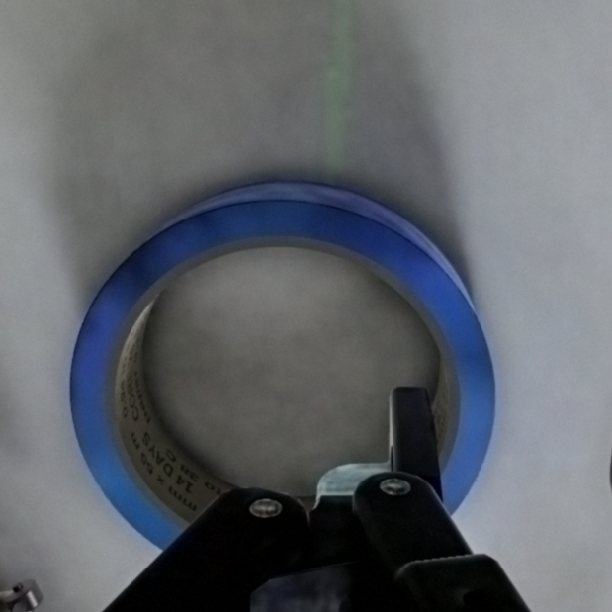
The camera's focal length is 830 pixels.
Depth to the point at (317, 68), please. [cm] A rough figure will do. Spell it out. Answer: nineteen centimetres
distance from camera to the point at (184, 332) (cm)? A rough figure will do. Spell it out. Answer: twenty-one centimetres
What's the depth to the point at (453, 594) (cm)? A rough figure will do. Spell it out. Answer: nine centimetres
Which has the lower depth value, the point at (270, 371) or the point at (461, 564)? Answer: the point at (461, 564)
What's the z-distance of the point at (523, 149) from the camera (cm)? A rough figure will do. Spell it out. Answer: nineteen centimetres
